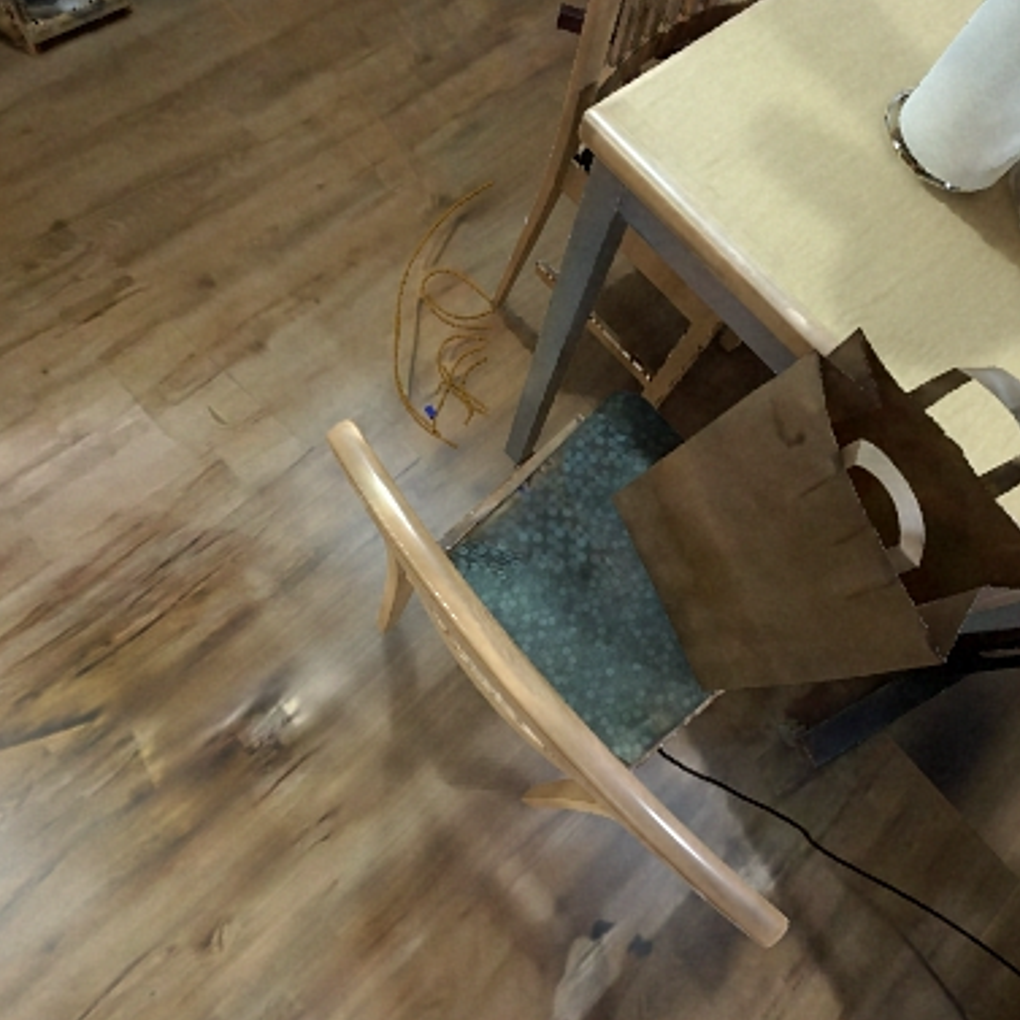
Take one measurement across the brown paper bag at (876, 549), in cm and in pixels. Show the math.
Physical size ≈ 29.2 cm
Edges: (790, 366), (930, 665)
Size in pixels = √((930 − 790)² + (665 − 366)²) = 330 px
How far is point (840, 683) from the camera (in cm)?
140.5
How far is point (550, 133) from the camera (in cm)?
164.2
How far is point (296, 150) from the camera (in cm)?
151.6
